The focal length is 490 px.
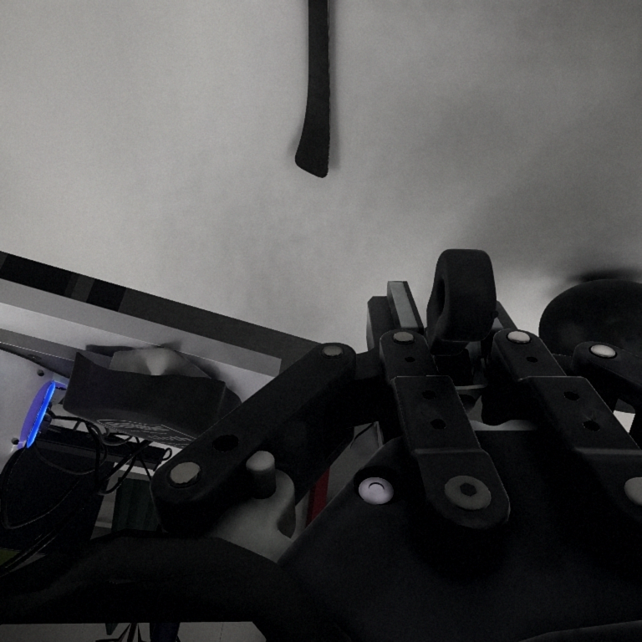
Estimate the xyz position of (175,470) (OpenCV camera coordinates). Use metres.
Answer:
(-0.025, 0.025, 0.083)

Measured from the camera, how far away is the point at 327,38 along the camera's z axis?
7.60 inches

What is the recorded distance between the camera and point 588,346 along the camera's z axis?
0.119m

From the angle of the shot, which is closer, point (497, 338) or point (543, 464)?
point (543, 464)

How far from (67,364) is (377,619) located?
1.862 ft

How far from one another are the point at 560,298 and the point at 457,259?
253mm

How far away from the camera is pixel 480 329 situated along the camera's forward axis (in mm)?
94

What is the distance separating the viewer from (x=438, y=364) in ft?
0.443

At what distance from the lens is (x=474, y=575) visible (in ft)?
0.221

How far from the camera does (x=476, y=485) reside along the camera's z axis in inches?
2.76

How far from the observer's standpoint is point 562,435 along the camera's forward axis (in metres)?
0.084

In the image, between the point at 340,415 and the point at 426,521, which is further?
the point at 340,415

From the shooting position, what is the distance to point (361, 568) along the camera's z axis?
69 millimetres

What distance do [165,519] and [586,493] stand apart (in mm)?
67

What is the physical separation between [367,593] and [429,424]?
3.1cm

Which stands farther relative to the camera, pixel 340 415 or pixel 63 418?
pixel 63 418

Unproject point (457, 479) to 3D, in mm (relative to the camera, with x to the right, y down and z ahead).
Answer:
(20, 23, 71)

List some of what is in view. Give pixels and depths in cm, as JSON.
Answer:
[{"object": "black pouch", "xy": [155, 410], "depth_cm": 45.5}]
